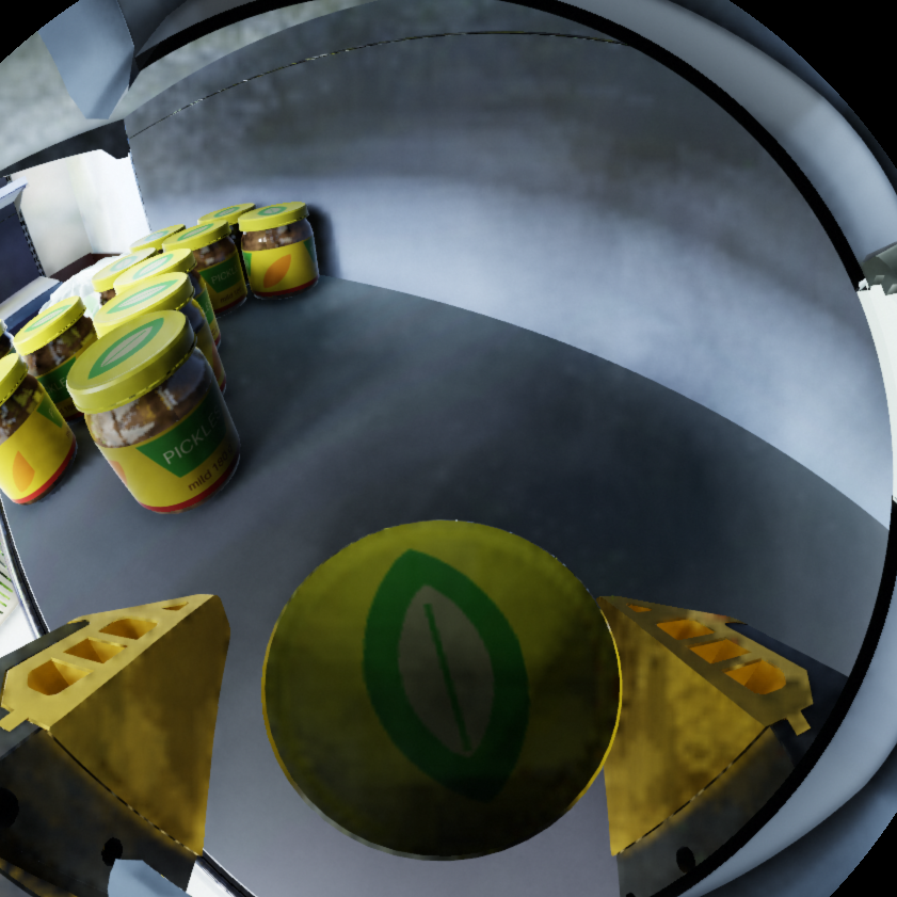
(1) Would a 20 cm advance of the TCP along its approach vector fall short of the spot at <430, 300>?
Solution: Yep
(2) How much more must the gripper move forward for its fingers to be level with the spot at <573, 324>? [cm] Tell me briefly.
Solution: 21.7 cm from the fingertips.
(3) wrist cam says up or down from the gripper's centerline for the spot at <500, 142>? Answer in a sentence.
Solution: It's up.
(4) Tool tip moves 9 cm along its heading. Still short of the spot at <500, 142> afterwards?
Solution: Yep
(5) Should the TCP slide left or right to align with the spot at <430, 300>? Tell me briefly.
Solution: The spot at <430, 300>? right.
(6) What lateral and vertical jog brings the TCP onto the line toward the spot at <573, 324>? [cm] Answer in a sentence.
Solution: You'd go 12.0 cm right and 5.9 cm up.
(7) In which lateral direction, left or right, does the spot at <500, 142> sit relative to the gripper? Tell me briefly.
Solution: Right!
